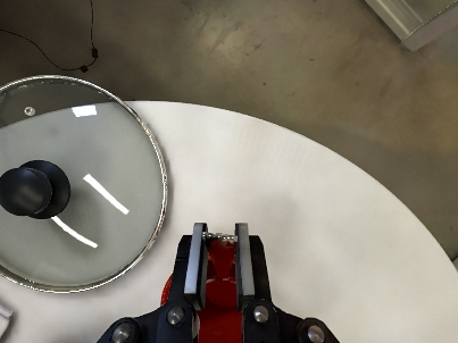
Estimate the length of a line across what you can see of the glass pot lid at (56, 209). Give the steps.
Actual size ≈ 24.4 cm
Endpoints: (56, 74), (56, 292)
Apparent size = 292 − 74 = 218 px
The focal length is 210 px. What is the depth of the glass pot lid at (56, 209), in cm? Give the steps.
Distance from the camera = focal length × actual size / apparent size = 210 × 24.4 / 218 = 23.5 cm
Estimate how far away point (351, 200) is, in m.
0.25
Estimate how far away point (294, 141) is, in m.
0.25
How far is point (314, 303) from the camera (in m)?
0.26
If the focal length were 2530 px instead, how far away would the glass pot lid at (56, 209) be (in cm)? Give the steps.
Distance from the camera = focal length × actual size / apparent size = 2530 × 24.4 / 218 = 283.2 cm
